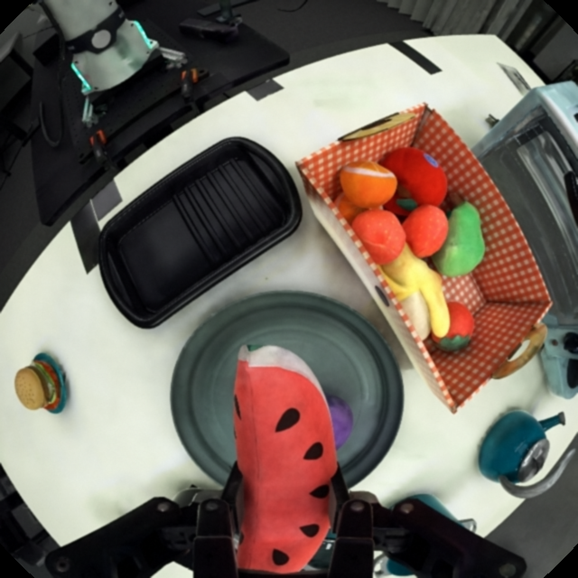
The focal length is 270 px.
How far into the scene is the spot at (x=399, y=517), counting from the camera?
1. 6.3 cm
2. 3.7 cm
1.
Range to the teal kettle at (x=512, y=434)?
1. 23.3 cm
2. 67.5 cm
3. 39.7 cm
1.
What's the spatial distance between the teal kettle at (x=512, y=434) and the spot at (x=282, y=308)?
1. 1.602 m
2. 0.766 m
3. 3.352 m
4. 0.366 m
4.
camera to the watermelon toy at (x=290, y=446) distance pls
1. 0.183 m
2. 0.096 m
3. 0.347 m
2.
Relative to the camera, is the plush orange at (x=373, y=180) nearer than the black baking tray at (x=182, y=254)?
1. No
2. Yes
2.
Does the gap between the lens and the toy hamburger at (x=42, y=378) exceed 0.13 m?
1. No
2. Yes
2.
